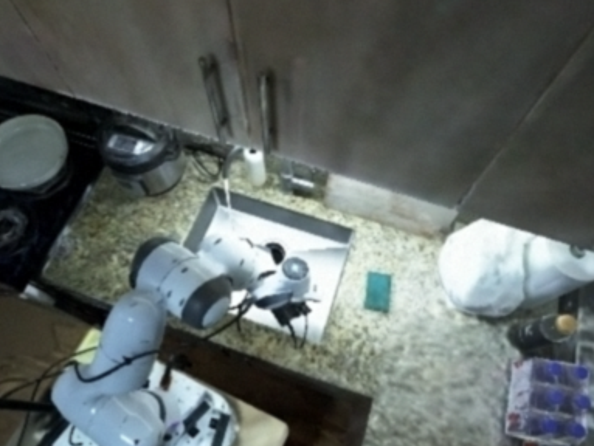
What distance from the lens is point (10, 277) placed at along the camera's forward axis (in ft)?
4.259

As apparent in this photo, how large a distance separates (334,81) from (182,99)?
316 mm

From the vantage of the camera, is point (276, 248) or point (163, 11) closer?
point (163, 11)

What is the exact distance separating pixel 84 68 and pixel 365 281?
95.4 centimetres

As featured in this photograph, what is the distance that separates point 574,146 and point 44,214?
1.436 meters

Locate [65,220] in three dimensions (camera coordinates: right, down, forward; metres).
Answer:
(-0.759, -0.008, 1.413)

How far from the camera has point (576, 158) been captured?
1.974ft

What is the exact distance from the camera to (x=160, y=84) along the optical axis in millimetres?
775

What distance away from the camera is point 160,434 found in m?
0.871

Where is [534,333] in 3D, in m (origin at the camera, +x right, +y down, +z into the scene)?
(0.638, 0.298, 1.187)

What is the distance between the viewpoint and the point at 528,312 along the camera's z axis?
133.3cm

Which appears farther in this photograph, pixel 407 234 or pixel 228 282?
pixel 407 234

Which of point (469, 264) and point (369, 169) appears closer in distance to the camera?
point (369, 169)

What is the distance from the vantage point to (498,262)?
117.3 cm

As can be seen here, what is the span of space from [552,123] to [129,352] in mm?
744

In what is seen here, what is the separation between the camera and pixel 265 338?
129.0cm

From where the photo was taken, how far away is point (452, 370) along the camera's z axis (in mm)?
1259
